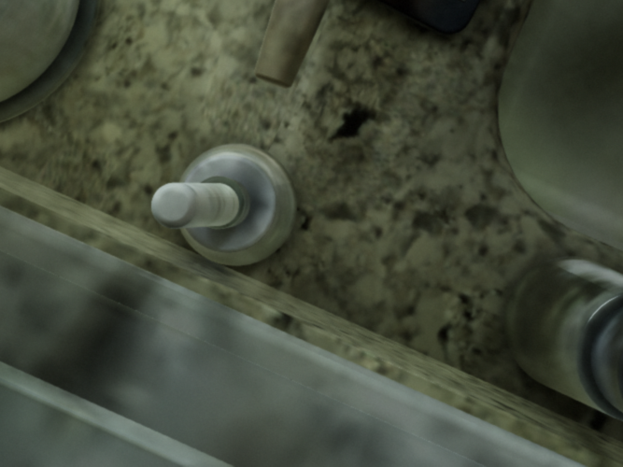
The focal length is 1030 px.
* **breadth of the brush:** 74 mm.
